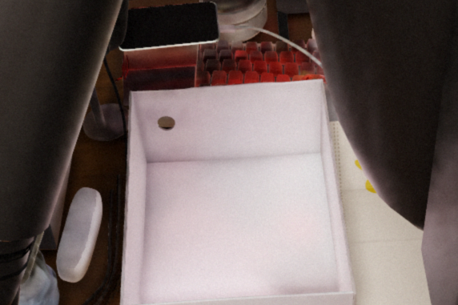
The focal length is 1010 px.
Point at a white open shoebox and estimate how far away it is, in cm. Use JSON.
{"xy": [215, 218], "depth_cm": 104.3}
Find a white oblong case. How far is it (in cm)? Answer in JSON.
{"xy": [70, 258], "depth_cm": 96.5}
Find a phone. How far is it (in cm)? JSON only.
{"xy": [150, 34], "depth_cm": 109.8}
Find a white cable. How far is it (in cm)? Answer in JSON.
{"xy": [233, 29], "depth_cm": 112.1}
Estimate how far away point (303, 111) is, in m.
1.048
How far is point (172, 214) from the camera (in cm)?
105.0
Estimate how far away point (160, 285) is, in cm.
99.0
